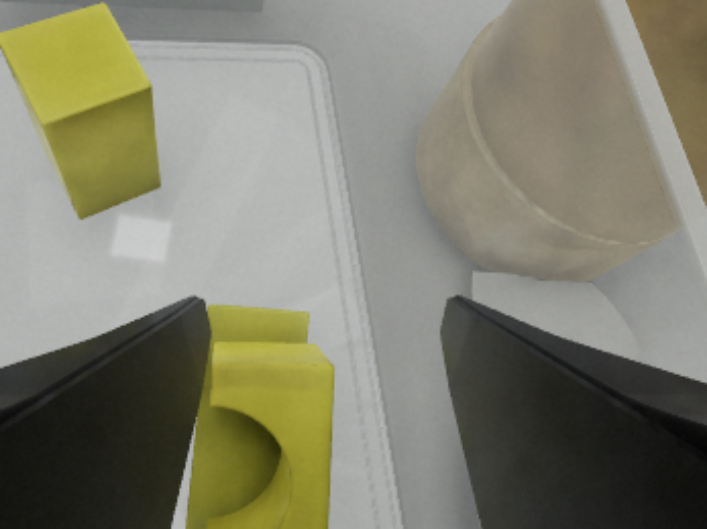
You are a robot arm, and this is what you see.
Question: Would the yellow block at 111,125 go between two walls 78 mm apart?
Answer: yes

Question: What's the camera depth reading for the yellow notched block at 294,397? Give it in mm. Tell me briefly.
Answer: About 143 mm.

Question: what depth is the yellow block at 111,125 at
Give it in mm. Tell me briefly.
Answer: I'd estimate 158 mm.

